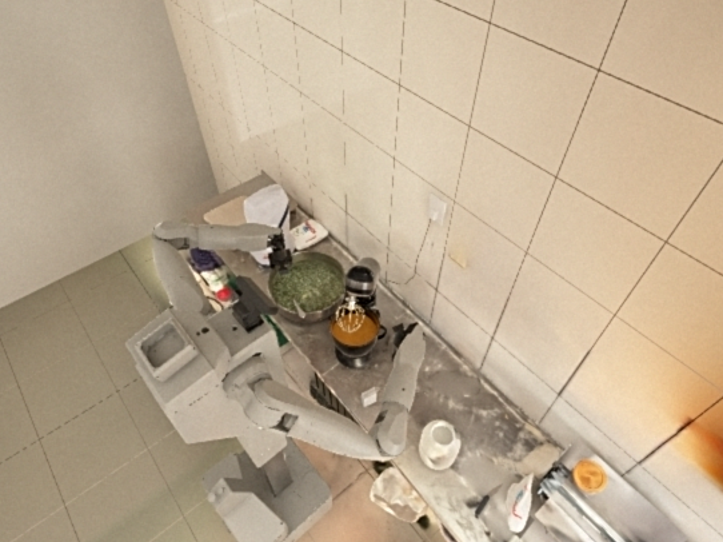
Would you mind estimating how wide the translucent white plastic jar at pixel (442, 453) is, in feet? 0.5
